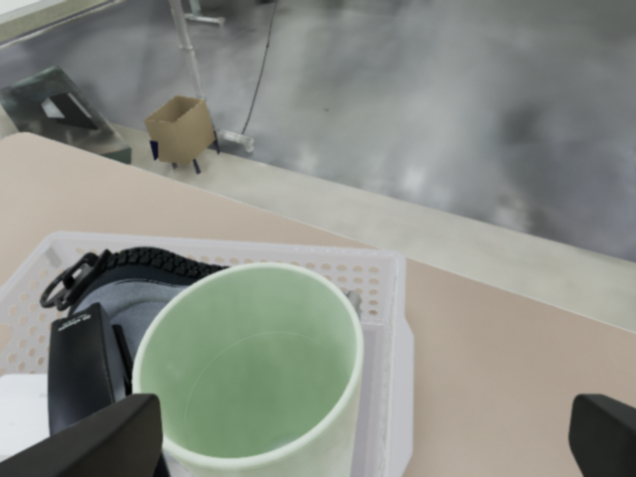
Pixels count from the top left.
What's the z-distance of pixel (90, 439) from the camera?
5.8 cm.

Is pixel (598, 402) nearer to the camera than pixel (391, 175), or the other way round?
Pixel (598, 402).

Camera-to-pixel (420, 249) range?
164.7 cm.

